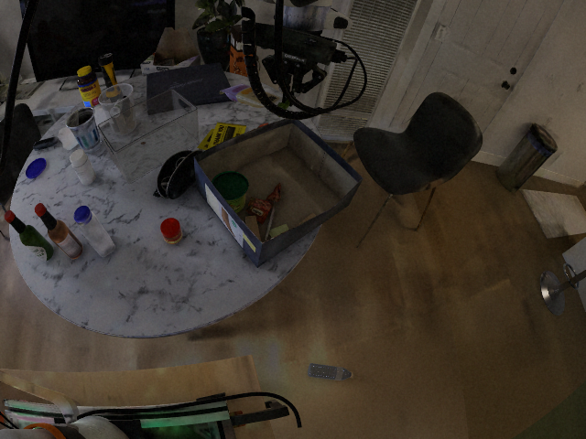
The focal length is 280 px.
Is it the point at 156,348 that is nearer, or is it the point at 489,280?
the point at 156,348

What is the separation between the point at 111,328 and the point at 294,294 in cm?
95.2

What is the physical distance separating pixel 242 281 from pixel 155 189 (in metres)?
0.341

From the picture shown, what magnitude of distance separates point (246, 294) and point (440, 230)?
1.577m

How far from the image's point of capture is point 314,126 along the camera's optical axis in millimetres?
919

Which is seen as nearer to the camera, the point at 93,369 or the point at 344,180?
the point at 344,180

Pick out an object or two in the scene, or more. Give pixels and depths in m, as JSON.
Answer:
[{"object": "chair", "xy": [410, 157], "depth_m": 1.356}, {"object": "clear storage container", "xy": [132, 151], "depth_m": 0.609}, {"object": "brown sauce bottle", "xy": [72, 248], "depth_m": 0.507}, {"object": "blue lid", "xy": [37, 168], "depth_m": 0.644}, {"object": "green bottle", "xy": [43, 248], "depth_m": 0.484}, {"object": "large open box", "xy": [272, 160], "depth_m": 0.796}]

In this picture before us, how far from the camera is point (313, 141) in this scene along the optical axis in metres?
0.735

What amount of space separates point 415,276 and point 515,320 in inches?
34.62

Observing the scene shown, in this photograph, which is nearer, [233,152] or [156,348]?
[233,152]

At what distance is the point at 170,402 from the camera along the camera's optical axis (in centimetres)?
38.2

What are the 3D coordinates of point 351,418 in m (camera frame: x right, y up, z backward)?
(0.262, -0.896, -1.035)

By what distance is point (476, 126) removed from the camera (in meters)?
1.089

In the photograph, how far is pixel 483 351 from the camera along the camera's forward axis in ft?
4.181

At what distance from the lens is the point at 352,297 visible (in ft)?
4.503

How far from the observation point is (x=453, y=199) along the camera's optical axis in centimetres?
190.5

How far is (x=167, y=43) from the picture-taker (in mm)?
1064

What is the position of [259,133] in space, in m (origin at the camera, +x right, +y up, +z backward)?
(-0.087, 0.225, -0.707)
